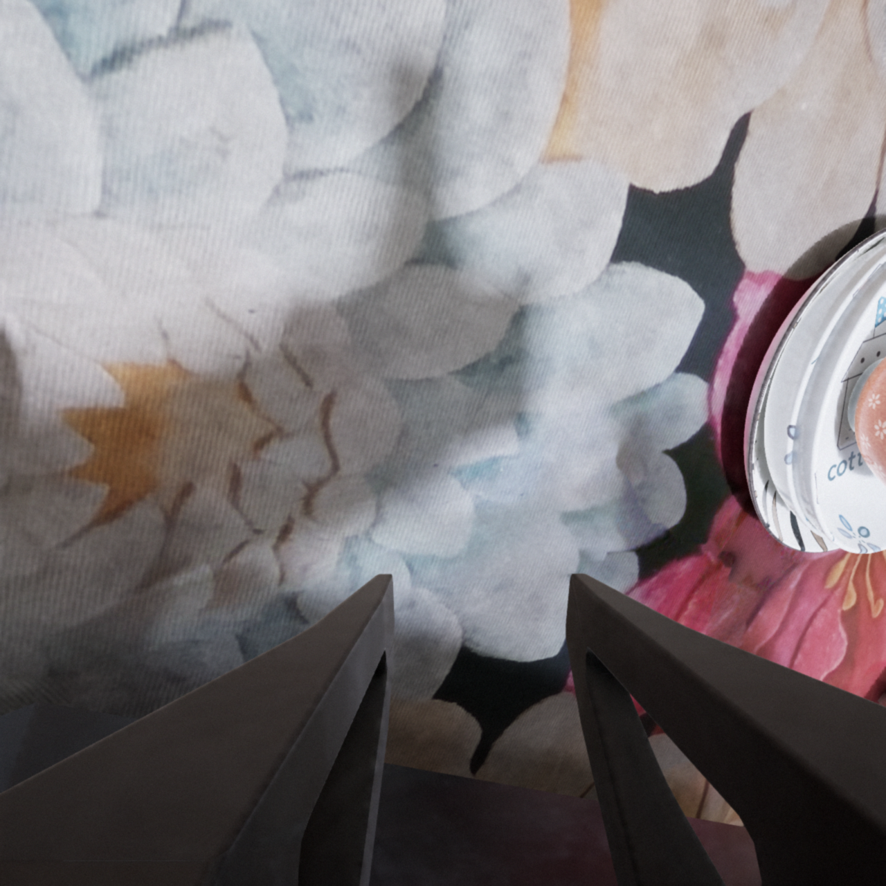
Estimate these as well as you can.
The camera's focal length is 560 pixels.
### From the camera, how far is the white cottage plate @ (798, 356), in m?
0.281

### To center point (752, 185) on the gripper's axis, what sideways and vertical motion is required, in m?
0.148 right, then 0.088 up

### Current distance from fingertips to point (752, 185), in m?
0.279

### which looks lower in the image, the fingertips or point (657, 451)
the fingertips

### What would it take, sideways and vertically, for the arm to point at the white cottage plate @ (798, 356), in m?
0.170 right, then 0.008 up

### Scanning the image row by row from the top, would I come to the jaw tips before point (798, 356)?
no

